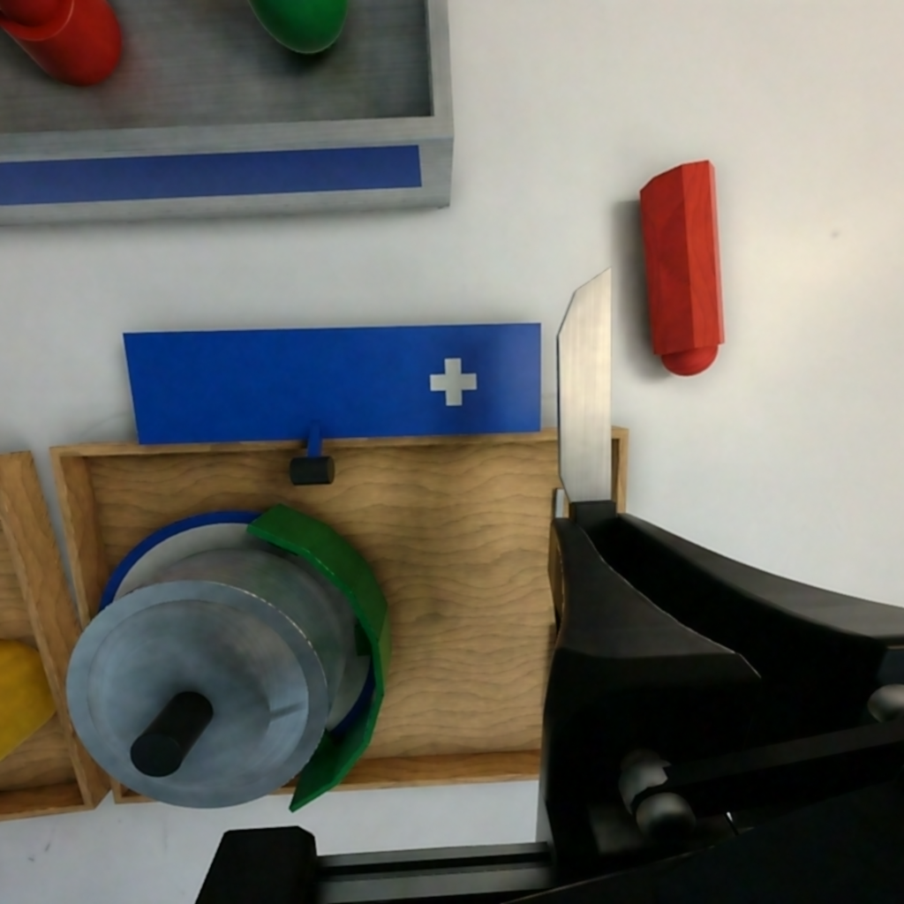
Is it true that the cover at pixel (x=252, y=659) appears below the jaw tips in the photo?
yes

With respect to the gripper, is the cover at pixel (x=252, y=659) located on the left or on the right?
left

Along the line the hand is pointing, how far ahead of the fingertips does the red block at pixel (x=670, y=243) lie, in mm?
approximately 62 mm

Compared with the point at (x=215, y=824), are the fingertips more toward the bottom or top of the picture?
top

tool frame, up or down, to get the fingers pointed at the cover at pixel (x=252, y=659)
down

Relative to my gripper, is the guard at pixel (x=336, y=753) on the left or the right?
left

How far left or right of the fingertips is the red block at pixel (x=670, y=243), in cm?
right 4.4 cm

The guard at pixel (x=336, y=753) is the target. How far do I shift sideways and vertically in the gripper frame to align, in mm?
left 92 mm and down 119 mm

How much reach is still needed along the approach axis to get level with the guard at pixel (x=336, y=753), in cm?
approximately 2.0 cm

